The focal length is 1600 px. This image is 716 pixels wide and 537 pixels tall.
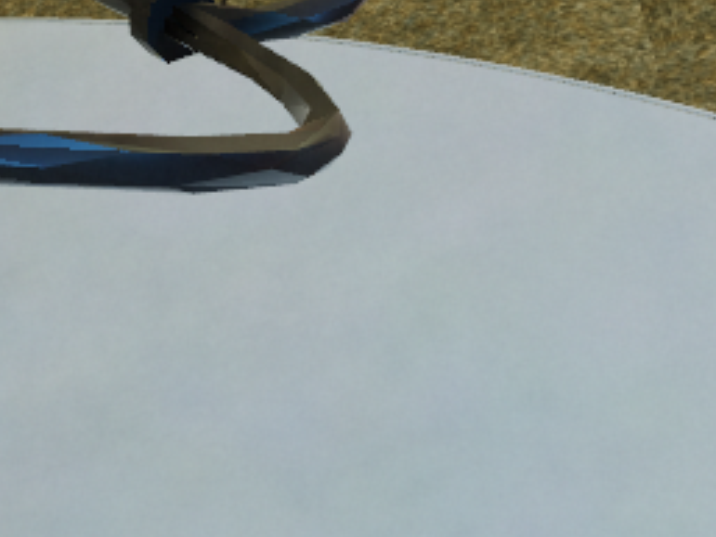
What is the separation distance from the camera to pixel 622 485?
334mm

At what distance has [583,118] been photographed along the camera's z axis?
1.307ft

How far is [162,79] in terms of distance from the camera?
1.463 feet

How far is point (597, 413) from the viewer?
34.6cm

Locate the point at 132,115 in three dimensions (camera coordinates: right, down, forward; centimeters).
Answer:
(-6.2, -4.2, 44.0)

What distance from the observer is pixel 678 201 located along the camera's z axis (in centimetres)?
37.5

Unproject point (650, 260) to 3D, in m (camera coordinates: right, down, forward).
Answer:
(0.066, -0.002, 0.367)

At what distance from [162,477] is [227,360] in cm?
3.3

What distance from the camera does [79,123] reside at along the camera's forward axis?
44.3 cm

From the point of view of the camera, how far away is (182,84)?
0.44m

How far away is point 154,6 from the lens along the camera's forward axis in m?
0.22

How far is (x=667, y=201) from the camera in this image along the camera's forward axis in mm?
376

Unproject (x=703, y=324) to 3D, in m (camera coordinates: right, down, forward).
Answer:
(0.075, 0.012, 0.353)
